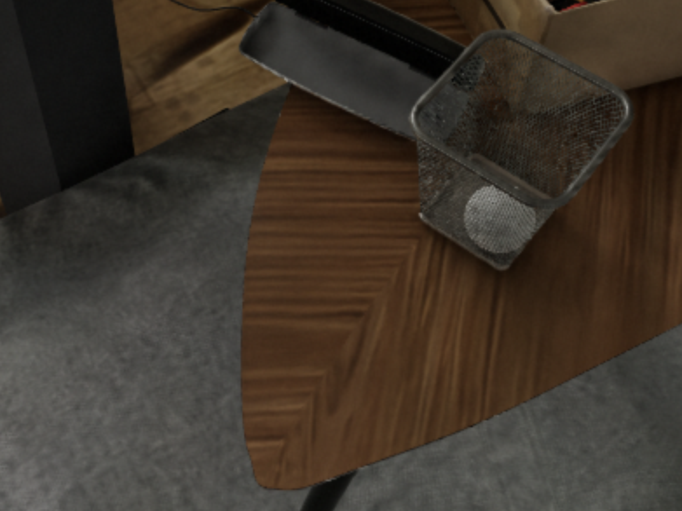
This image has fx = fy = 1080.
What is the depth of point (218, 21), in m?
2.07
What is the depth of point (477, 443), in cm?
107.6
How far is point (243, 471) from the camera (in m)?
1.08
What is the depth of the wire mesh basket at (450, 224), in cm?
66.6
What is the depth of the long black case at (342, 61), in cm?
72.3
